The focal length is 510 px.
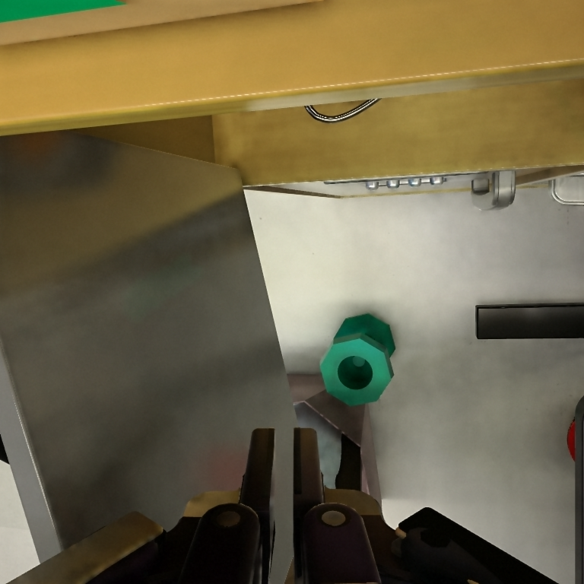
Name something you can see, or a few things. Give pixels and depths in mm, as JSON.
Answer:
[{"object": "green spool-shaped stand", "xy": [367, 369], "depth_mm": 978}]

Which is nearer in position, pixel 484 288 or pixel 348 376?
pixel 348 376

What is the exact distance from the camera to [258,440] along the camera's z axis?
133 mm

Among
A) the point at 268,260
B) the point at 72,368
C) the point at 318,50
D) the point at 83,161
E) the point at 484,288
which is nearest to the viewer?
the point at 318,50

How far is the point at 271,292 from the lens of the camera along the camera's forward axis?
1.16 meters

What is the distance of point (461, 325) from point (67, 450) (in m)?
1.02

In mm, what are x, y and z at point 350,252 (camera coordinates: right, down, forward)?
(126, -87, 1101)

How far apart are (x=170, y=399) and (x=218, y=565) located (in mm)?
130

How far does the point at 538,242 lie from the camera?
101.5 cm

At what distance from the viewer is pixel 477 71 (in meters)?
0.08

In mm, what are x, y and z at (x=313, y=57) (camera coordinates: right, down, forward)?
(4, -41, 89)

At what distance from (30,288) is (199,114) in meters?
0.08

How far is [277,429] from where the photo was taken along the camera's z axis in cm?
33.0

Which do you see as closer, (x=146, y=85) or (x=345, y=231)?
(x=146, y=85)

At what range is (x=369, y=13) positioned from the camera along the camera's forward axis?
0.281ft

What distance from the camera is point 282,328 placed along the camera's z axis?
1.16 m

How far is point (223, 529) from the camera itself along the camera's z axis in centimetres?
9.4

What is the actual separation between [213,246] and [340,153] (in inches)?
4.60
